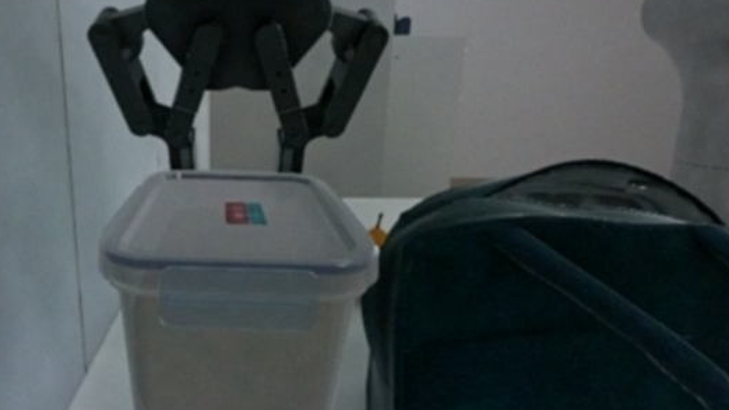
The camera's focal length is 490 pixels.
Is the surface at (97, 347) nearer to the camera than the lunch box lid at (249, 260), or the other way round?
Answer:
lunch box lid at (249, 260)
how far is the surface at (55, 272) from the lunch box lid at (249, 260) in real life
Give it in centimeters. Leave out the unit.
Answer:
25.6
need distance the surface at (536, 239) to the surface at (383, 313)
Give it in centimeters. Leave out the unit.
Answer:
8.8
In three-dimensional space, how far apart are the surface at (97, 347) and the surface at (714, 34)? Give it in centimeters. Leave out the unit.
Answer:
77.1
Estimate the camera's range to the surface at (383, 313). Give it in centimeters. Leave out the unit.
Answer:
29.5
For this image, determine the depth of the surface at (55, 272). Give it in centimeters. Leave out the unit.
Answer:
30.8
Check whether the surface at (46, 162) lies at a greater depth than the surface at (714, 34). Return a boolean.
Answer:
false
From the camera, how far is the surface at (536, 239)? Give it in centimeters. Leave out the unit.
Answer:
28.5
